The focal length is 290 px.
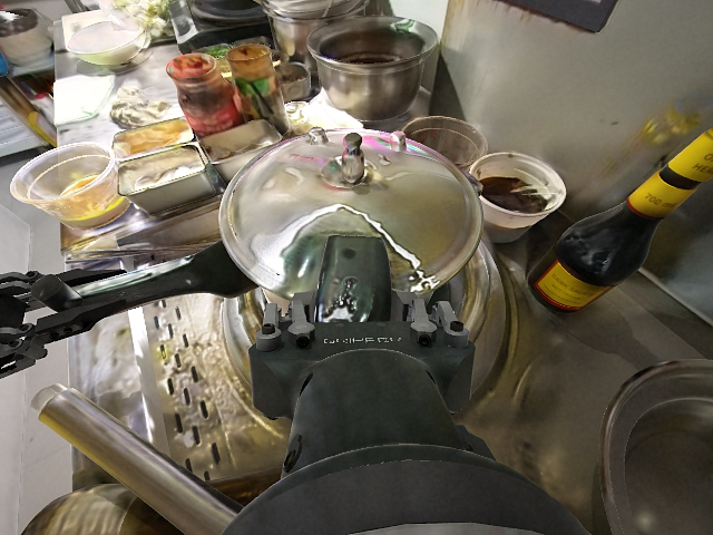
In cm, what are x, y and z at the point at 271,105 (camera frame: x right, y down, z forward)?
(-16.7, -31.9, 57.8)

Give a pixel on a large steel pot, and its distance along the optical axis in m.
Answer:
(380, 84), 0.578 m

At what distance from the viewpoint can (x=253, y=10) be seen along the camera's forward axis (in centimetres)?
87.8

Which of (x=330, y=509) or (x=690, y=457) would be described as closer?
(x=330, y=509)

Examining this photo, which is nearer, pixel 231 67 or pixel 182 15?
pixel 231 67

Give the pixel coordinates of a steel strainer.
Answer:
[162,482]

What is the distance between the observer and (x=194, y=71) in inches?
21.46

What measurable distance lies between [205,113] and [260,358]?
0.577m

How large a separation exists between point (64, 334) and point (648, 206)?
558 mm

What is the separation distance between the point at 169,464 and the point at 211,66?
0.620 metres

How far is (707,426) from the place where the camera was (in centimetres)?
35.3

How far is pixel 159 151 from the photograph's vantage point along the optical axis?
53.0 centimetres

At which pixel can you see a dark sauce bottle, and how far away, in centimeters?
[565,287], 39.8 centimeters

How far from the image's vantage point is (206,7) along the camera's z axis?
0.894m

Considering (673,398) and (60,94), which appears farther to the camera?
(60,94)

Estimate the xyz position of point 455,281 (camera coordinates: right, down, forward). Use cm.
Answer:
(14.5, 2.0, 43.2)

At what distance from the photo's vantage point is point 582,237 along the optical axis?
1.176 ft

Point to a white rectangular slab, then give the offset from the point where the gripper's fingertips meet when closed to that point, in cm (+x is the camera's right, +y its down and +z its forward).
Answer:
(82, 104), offset (-67.8, -42.4, 49.6)

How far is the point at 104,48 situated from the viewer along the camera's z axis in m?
0.898

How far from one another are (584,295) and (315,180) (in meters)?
0.380

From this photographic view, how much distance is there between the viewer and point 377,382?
0.248 ft
